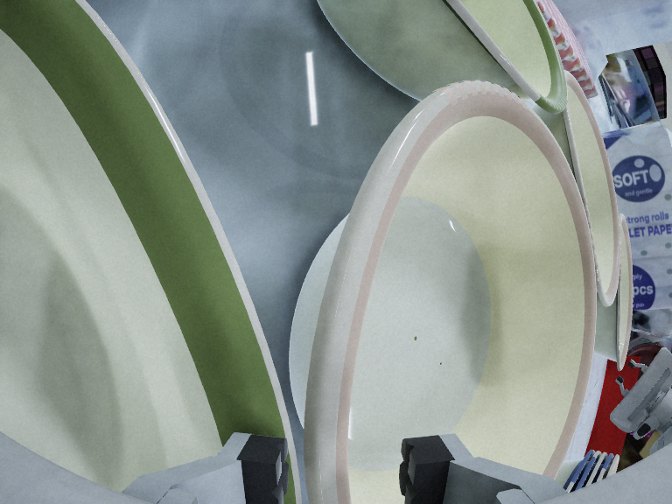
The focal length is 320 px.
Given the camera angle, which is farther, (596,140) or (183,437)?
(596,140)

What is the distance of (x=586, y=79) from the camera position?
88.3cm

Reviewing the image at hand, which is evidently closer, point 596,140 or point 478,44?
point 478,44

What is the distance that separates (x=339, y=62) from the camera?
267 mm

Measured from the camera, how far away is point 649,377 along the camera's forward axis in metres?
0.419

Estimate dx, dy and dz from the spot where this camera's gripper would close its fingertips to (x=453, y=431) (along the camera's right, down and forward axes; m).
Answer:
(0.126, 0.138, 0.222)

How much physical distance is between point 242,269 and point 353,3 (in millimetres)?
225

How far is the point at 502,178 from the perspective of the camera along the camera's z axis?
0.855 feet

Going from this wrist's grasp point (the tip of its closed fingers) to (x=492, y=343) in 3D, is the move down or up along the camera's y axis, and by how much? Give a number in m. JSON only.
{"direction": "down", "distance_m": 0.051}

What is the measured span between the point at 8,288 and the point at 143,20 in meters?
0.204

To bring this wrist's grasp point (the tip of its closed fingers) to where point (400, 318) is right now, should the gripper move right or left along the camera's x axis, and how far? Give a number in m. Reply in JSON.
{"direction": "right", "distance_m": 0.054}

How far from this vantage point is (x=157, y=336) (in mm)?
91

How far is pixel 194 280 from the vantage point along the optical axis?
7.3 cm

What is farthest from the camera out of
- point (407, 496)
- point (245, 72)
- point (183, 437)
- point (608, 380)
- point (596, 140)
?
point (608, 380)

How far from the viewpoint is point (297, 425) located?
21.9cm

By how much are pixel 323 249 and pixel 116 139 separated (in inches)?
5.90

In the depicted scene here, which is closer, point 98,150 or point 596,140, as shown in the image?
point 98,150

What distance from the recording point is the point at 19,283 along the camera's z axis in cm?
11.9

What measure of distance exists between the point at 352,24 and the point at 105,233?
0.251m

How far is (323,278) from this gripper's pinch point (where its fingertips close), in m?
0.098

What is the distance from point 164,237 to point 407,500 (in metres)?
0.089

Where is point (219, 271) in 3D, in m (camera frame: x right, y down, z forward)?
(-0.028, 0.005, 0.075)

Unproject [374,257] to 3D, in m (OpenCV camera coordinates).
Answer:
(0.011, 0.002, 0.097)

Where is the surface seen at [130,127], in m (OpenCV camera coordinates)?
(-0.048, -0.029, 0.062)

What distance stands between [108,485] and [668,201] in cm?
146.8

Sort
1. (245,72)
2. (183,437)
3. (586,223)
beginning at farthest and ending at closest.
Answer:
(586,223) > (245,72) > (183,437)

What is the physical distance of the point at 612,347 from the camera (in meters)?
0.469
